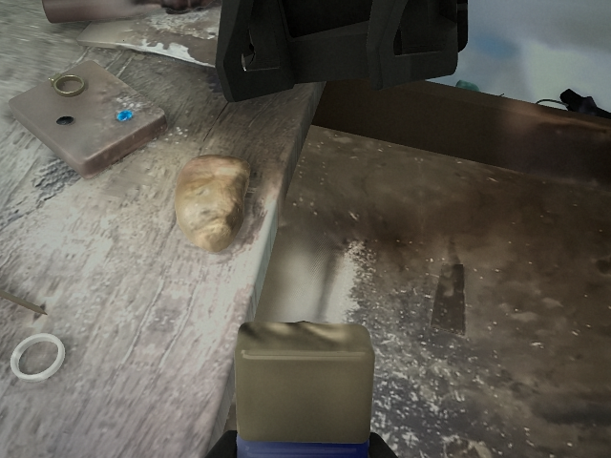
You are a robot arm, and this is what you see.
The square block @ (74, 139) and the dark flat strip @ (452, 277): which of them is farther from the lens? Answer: dark flat strip
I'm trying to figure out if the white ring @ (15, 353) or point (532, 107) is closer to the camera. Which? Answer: white ring @ (15, 353)
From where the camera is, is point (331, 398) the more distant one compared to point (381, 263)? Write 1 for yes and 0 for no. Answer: 0
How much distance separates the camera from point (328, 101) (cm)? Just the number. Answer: 47.4
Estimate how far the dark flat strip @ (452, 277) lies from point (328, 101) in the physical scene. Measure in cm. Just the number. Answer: 19.0
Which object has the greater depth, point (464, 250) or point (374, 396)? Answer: point (464, 250)
